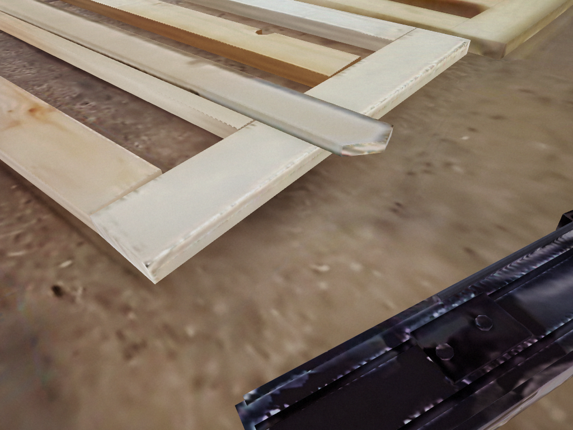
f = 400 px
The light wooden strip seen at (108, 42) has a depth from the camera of 50.3 cm.
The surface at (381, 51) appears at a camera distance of 51.7 cm.
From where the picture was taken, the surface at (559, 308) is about 20.3 cm away.
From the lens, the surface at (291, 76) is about 49.5 cm away.
